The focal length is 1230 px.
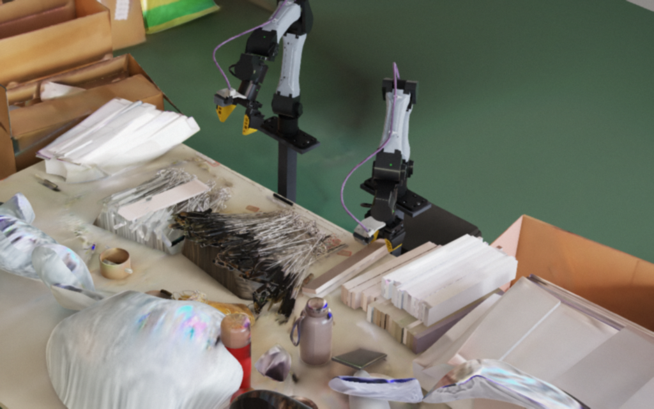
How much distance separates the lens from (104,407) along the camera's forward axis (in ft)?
8.933

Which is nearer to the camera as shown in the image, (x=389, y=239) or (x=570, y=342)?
(x=570, y=342)

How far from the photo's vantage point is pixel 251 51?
3485mm

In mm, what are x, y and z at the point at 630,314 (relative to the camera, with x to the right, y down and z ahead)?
(881, 320, 3591)

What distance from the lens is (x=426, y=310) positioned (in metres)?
3.014

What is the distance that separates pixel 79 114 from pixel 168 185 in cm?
50.2

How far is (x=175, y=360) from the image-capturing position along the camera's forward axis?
2720 mm

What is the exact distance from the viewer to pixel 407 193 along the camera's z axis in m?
3.594

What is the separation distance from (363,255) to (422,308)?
0.321m

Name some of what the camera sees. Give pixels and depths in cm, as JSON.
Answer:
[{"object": "long rectangular box", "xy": [332, 276], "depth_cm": 320.9}, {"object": "crumpled plastic bag", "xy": [364, 392], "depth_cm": 277.4}]

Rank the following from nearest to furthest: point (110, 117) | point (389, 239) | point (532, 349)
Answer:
1. point (532, 349)
2. point (389, 239)
3. point (110, 117)

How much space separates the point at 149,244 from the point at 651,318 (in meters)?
1.447

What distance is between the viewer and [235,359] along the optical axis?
2.785 meters

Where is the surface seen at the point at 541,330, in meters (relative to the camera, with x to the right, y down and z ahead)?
(0.499, 0.292, 2.876)

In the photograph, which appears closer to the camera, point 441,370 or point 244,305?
point 441,370

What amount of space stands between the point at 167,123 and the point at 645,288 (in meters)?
1.515

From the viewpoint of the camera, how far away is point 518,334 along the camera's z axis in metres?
2.838

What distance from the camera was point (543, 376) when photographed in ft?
8.936
